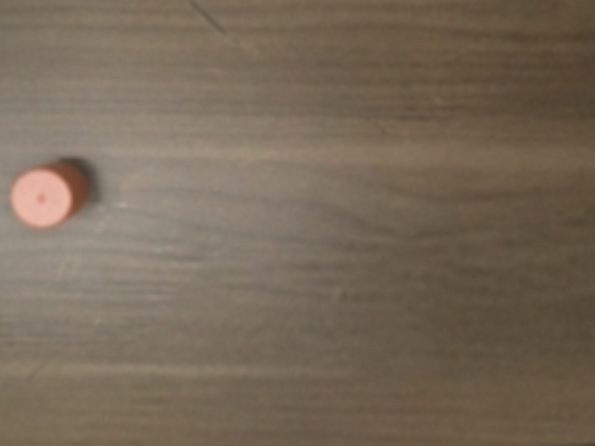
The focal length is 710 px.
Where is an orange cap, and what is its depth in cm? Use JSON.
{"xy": [69, 193], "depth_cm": 30.9}
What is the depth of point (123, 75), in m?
0.326
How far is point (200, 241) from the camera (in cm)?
33.9
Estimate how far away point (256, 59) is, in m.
0.330
